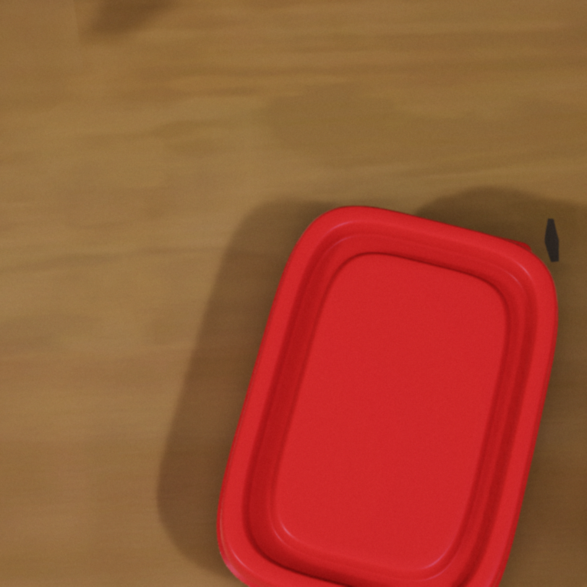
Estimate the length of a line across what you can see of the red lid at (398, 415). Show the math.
Physical span ≈ 8.8 cm
Opposite edges: (250, 382), (534, 446)
Span in the image = √((534 − 250)² + (446 − 382)²) = 291 px
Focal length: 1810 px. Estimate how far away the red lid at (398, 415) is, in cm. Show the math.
Depth = focal length × physical span ÷ span in the image = 1810 × 8.8 ÷ 291 = 54.7 cm
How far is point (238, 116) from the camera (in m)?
0.623
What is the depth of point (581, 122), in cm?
62.5
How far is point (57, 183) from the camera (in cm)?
61.1
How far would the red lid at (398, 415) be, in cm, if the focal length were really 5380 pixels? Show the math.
Depth = focal length × physical span ÷ span in the image = 5380 × 8.8 ÷ 291 = 162.7 cm
